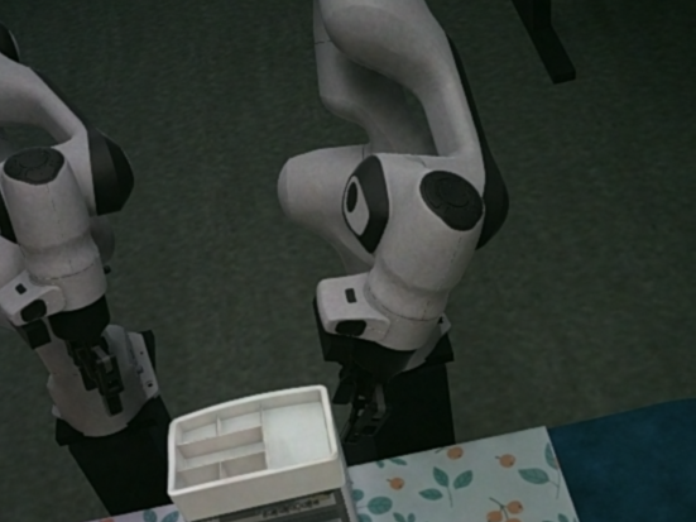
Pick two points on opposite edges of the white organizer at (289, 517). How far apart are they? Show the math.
Real size: about 22.2 cm
Edge pixels: (176, 507), (347, 468)
Size in the image = sqrt((347 - 176)^2 + (507 - 468)^2) = 175 px
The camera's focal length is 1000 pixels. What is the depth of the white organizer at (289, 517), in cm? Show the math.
Depth = focal length * real size / size in the image = 1000 * 22.2 / 175 = 126.9 cm
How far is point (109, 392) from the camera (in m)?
1.25
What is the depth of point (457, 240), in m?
0.97
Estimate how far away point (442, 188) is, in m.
0.97
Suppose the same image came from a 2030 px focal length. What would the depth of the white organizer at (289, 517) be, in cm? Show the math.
Depth = focal length * real size / size in the image = 2030 * 22.2 / 175 = 257.5 cm
